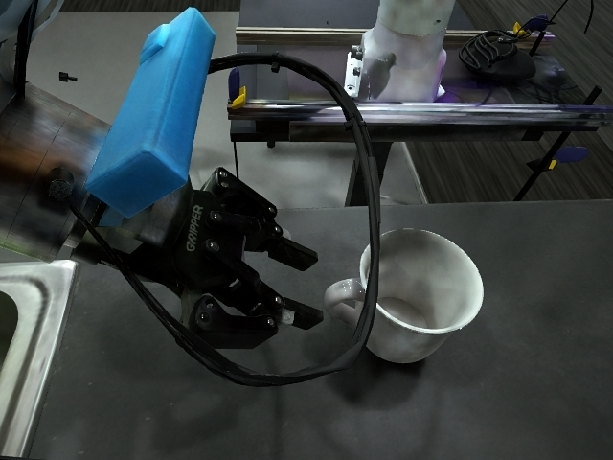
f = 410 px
Operator: Camera-to-point at (92, 259) range?
Robot: 8.9 in
Operator: Compute the norm of the vector from the point at (310, 73) to the point at (308, 23).
Robot: 32.2 in
Operator: I want to know how far the point at (588, 295) is from the camera.
Robot: 16.7 in
Operator: I'd like to know which is nearer the camera: the point at (320, 125) or the point at (351, 103).
Robot: the point at (351, 103)
Operator: Where along the depth axis is the point at (310, 73), counting from the camera?
Robot: 10.1 in
Operator: At what distance from the camera does the point at (308, 23) appear?
Robot: 38.4 in
